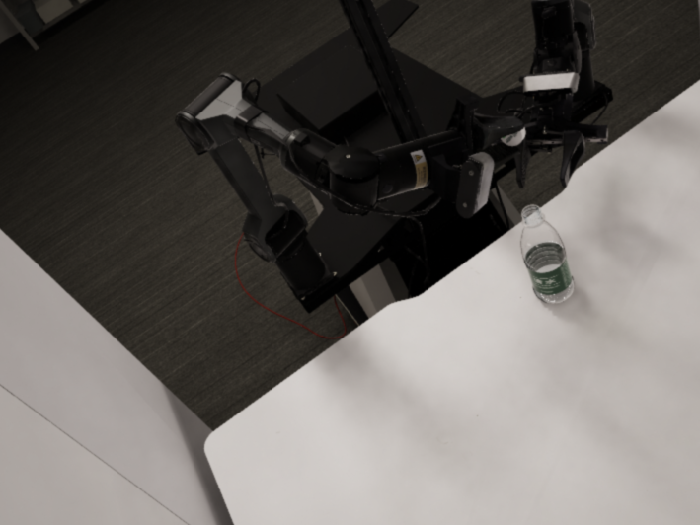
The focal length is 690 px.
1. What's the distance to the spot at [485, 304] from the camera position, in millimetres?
Approximately 1107 mm.
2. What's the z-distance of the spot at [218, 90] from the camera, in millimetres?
Approximately 917 mm.
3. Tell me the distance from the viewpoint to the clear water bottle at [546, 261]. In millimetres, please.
Approximately 982 mm.
